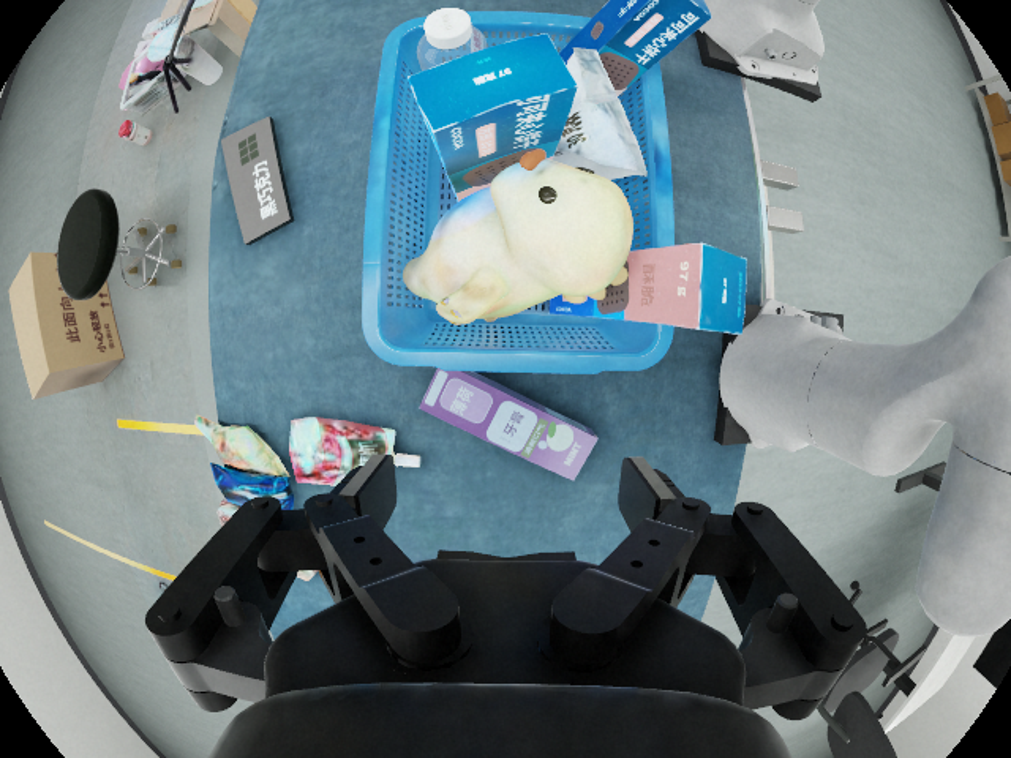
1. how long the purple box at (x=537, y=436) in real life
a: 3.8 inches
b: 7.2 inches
b
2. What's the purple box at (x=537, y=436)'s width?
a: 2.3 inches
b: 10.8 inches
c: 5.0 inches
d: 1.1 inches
a
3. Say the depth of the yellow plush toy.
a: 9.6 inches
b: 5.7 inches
a
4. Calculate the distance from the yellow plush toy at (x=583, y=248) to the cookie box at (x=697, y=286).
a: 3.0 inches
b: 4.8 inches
a
